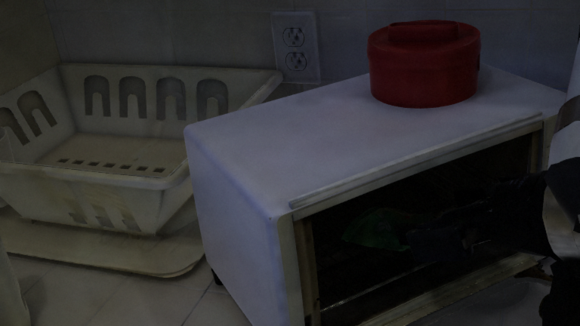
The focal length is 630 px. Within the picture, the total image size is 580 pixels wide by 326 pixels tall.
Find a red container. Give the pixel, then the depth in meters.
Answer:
[409, 69], 0.648 meters

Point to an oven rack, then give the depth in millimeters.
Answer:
[397, 276], 633 millimeters

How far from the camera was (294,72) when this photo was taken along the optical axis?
39.31 inches

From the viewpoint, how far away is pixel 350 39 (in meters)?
0.95

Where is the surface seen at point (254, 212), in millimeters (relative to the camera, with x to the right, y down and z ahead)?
(-30, 42, 537)

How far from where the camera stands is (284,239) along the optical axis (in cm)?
52.6

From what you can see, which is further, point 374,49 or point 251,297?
point 374,49

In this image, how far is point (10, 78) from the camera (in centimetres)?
105.6

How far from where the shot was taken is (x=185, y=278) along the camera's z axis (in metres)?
0.78

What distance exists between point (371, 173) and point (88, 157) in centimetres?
65.9

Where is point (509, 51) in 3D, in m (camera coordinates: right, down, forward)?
(0.302, -0.153, 0.872)

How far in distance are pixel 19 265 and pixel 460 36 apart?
62.9 cm

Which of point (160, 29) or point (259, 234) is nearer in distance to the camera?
point (259, 234)

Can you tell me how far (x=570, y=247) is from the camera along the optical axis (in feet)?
1.58

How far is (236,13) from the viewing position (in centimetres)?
99.1

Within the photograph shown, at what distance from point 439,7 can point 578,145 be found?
1.781ft

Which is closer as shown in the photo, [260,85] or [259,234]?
[259,234]

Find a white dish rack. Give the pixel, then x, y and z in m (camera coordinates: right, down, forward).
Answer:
(127, 213), at (-0.209, 0.065, 0.815)

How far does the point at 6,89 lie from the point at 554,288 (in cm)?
89.7

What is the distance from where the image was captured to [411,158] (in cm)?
56.6
